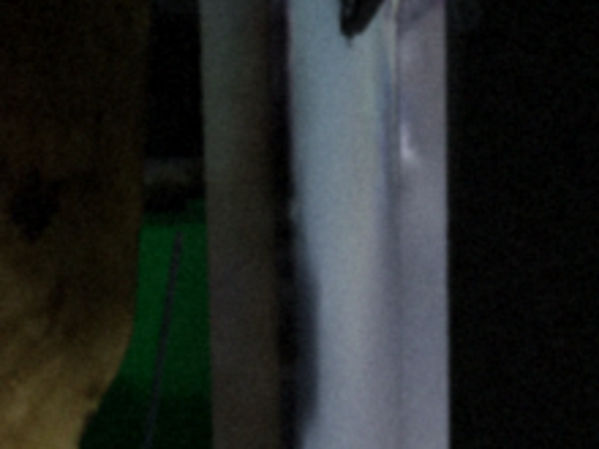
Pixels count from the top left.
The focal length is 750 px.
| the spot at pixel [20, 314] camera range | 429 millimetres. |
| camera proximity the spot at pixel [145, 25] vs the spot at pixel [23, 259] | The spot at pixel [23, 259]. |
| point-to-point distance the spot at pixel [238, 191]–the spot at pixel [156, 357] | 1550 millimetres. |
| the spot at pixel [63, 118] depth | 457 millimetres. |
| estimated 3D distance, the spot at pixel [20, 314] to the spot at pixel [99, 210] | 103 millimetres. |
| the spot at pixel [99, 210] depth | 506 millimetres. |
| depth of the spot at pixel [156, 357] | 1603 millimetres. |
